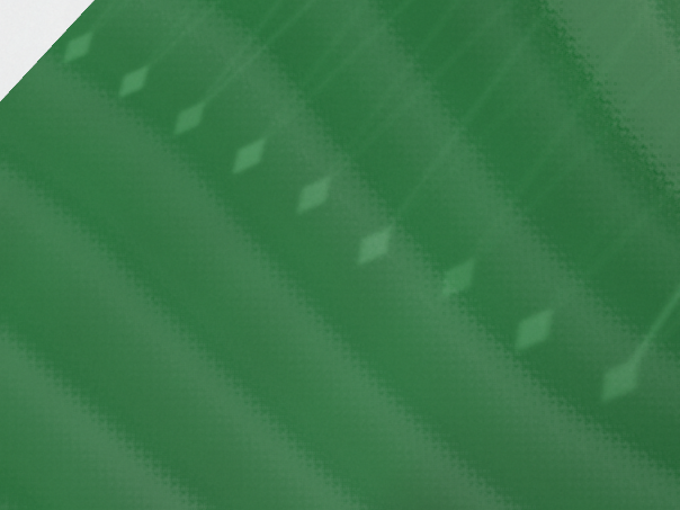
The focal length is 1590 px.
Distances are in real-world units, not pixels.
Now find how far point (118, 139) is from point (508, 222).
=> ~6.9 cm
Along the viewing direction, how far away is point (644, 461)?
=> ~19.3 cm
So how far away from us is point (171, 248) in this picture?
=> ~23.9 cm
which of point (459, 506) and point (291, 247) does the camera see from farther away
=> Point (291, 247)
I want to know how far point (508, 222) is from the camera.
=> ~22.0 cm
